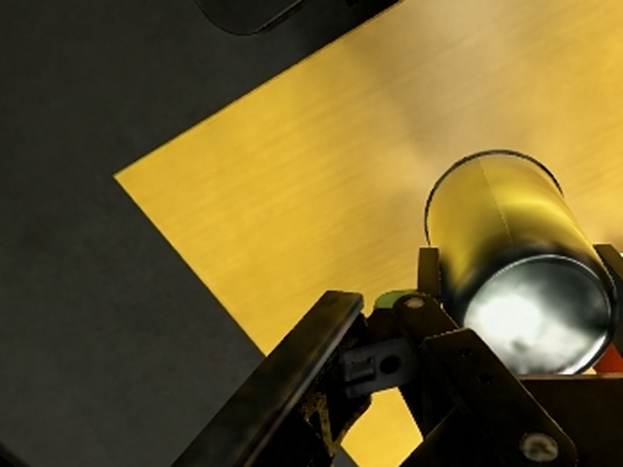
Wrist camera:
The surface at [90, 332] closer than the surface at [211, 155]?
no

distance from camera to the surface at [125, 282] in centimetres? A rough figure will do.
~128 cm

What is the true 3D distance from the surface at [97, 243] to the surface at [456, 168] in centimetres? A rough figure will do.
~118 cm

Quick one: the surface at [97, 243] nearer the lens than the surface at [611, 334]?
no

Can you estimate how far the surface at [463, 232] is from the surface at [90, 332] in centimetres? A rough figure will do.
~137 cm

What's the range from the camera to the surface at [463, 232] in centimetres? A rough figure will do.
~14 cm

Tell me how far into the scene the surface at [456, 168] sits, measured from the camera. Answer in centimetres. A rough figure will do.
~20 cm

